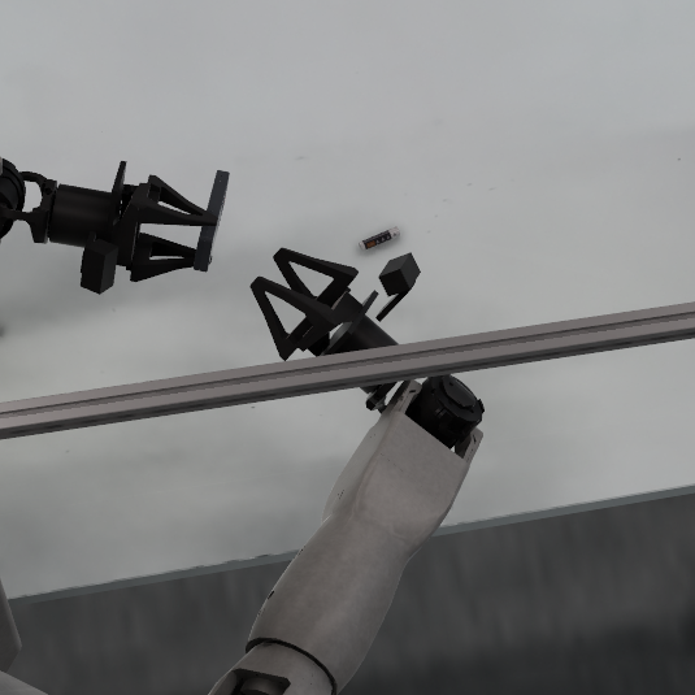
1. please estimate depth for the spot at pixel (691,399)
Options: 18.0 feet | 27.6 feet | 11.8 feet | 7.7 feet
11.8 feet
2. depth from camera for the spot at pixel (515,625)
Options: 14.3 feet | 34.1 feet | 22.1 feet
14.3 feet
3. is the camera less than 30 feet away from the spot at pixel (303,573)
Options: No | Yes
Yes
